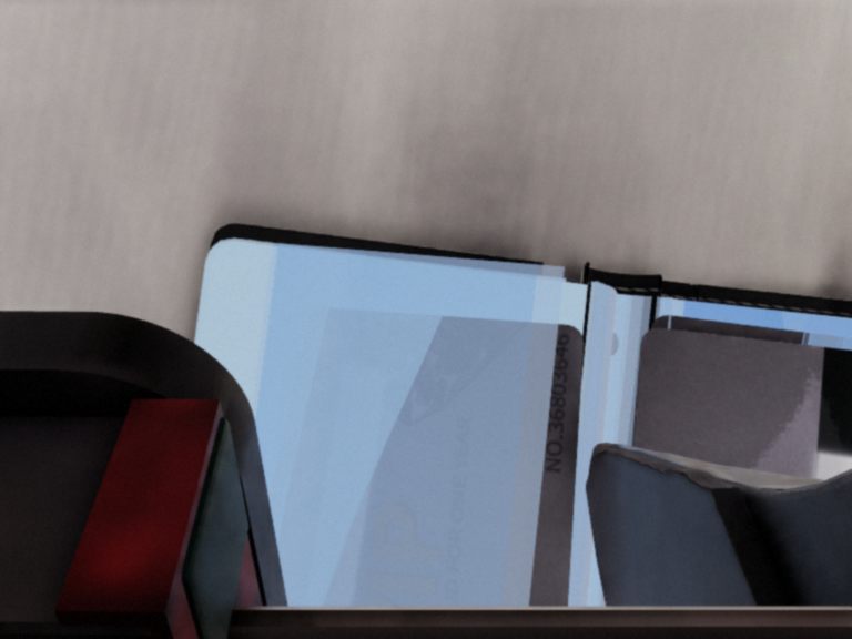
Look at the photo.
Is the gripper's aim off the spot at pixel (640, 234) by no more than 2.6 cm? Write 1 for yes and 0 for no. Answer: 0
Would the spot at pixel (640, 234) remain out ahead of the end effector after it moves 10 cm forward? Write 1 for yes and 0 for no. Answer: 0
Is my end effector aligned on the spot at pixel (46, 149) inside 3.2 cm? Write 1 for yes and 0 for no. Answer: 0
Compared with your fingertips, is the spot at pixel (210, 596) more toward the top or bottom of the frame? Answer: bottom
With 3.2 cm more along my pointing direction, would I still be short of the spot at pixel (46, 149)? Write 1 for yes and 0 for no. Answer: 1
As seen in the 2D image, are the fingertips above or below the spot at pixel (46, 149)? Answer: below
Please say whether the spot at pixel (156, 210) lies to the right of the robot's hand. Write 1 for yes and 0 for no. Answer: 0
